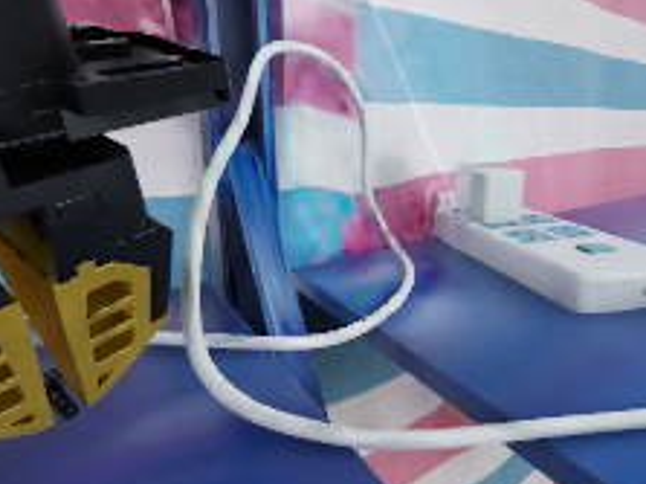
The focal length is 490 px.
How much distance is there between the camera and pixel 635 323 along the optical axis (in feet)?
0.824

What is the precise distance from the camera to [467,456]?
1.838 ft

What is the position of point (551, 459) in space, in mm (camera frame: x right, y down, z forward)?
(84, 79, 166)

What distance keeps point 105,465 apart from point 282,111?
0.228 meters

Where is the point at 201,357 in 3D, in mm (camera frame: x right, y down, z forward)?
(-39, 41, 195)

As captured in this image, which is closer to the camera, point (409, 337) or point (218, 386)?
point (218, 386)

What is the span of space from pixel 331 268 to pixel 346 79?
137mm

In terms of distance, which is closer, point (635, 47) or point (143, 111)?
point (143, 111)

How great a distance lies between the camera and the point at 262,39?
31.1 cm

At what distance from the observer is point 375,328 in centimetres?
27.6

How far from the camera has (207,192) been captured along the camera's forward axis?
8.92 inches

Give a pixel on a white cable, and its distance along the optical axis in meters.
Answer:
(378, 441), 0.174 meters

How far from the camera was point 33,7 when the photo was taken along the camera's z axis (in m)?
0.106

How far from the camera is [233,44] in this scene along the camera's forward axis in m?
0.335

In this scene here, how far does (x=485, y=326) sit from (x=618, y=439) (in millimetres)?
105

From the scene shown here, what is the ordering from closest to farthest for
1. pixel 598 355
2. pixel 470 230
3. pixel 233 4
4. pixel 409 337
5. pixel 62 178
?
1. pixel 62 178
2. pixel 598 355
3. pixel 409 337
4. pixel 233 4
5. pixel 470 230

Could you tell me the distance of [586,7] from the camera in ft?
1.653

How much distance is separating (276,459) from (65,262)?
0.100 meters
